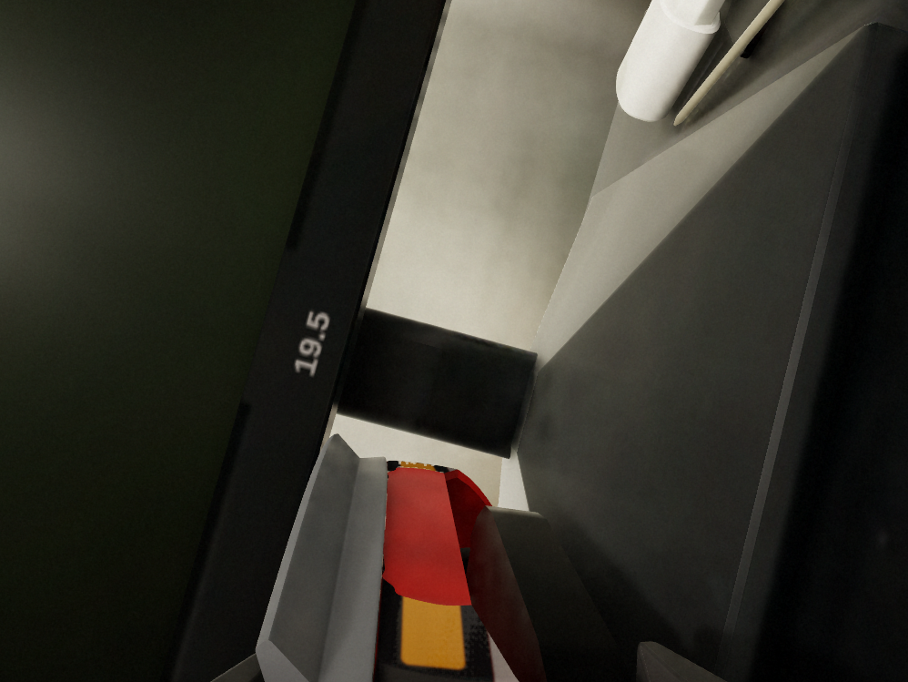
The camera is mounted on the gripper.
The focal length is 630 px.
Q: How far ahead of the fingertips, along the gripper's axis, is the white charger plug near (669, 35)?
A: Around 0.127 m forward.
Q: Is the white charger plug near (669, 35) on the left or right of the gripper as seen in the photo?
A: Right.
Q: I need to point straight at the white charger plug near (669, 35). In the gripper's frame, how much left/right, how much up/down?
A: You'd move 0.073 m right and 0.136 m up.
